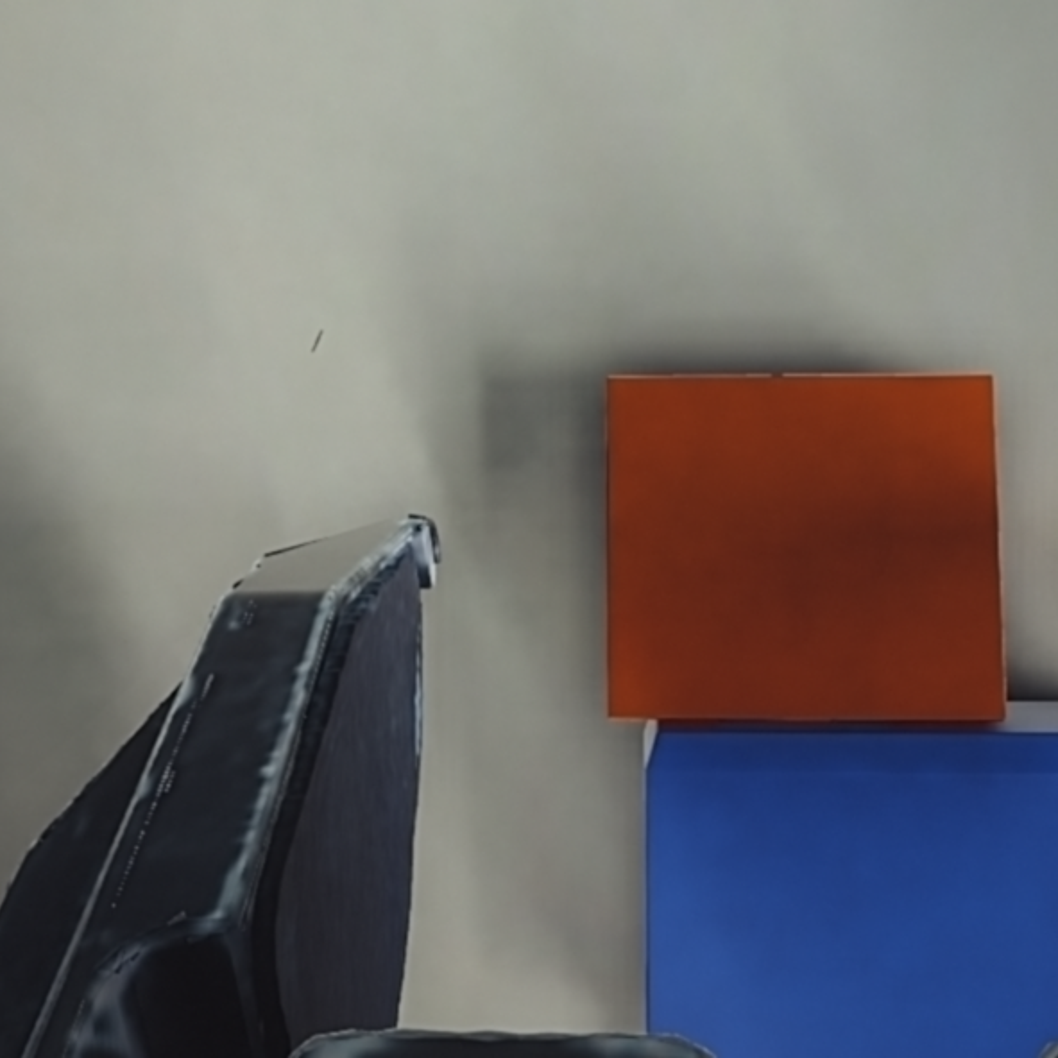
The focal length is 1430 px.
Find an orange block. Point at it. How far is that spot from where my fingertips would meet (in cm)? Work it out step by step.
Where the fingertips would meet: at (762, 547), depth ≈ 11.0 cm
Orange block: at (879, 546), depth ≈ 11.6 cm
Ahead = object depth - fingertip depth = 11.6 - 11.0 = 0.6 cm
Right of the fingertips ≈ 1.0 cm
Down from the fingertips ≈ 0.1 cm
Total distance = √(ahead² + right² + down²) = √(0.6² + 1.0² + 0.1²) = 1.2 cm
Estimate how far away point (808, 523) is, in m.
0.117
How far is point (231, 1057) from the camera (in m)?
0.060
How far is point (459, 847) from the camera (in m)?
0.131
